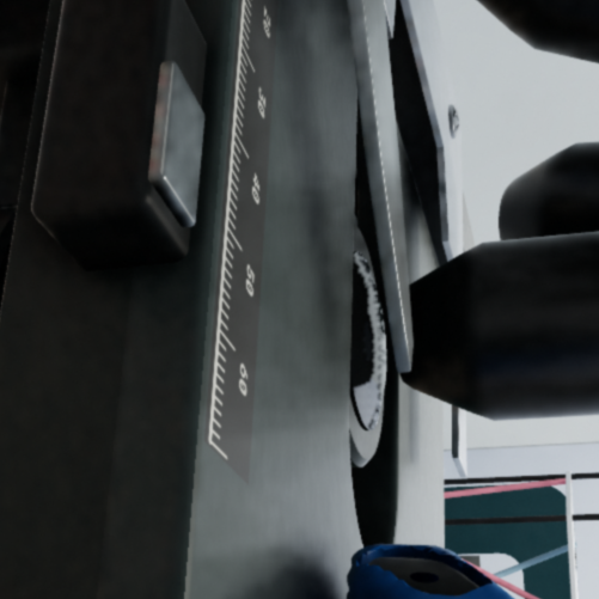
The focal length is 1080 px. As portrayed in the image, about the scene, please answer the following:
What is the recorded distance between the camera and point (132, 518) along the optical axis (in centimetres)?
7.4

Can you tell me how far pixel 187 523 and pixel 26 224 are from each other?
0.03 m

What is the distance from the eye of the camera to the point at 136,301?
82 millimetres

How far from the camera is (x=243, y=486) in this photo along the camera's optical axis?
0.09 meters

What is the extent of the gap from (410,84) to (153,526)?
10.7 cm

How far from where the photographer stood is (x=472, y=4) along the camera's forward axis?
1.64m

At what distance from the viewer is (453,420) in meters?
0.17

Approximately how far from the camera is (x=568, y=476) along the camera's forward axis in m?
1.08

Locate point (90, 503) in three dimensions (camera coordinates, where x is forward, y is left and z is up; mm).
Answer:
(76, 15, -14)

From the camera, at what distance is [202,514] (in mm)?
76

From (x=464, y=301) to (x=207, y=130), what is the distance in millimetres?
51

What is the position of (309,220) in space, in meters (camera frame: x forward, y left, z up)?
(0.114, -0.001, 0.008)

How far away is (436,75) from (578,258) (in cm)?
5.4

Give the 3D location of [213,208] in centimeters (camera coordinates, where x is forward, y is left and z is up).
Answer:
(8.5, 0.7, 0.7)

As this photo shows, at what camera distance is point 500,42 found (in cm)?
162.1

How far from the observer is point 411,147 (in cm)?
18.0

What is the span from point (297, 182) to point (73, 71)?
0.106 ft
